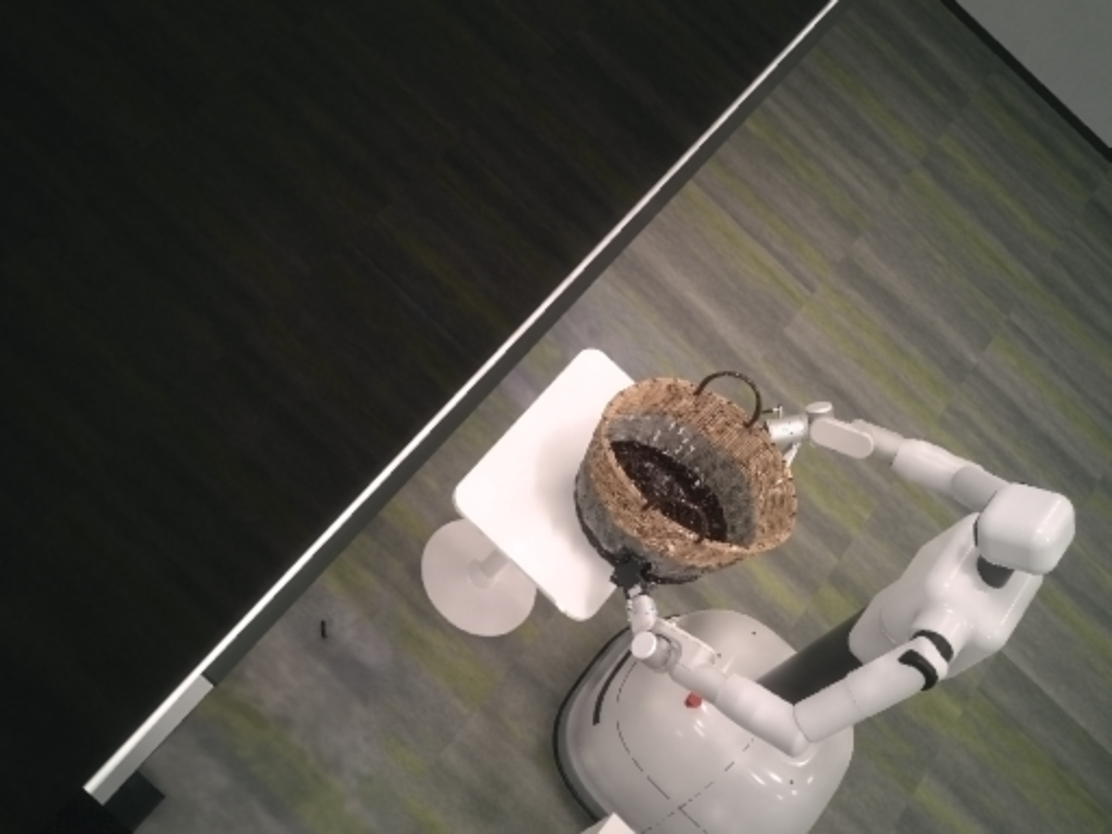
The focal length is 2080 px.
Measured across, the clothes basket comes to 44cm.
